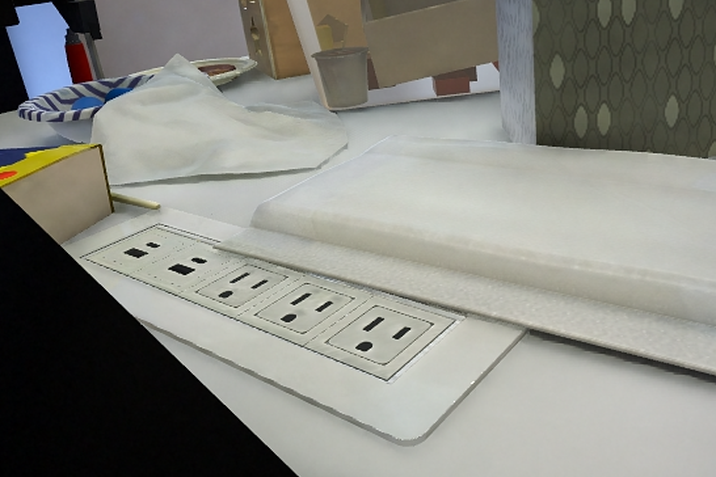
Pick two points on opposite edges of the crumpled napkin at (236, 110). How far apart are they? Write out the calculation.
Physical size ≈ 18.3 cm
Edge pixels: (93, 123), (318, 104)
Size in pixels = sqrt((318 - 93)^2 + (123 - 104)^2) = 226 px
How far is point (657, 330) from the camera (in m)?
0.209
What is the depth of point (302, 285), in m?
0.269
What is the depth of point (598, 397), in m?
0.190
